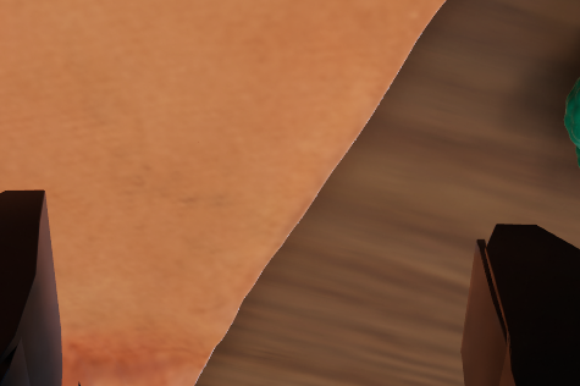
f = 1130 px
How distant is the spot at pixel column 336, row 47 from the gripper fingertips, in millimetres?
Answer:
80
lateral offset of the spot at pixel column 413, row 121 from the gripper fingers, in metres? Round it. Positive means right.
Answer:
0.03
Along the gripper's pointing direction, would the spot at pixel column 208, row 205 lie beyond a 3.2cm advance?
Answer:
yep
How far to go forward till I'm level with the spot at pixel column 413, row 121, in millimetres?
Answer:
81
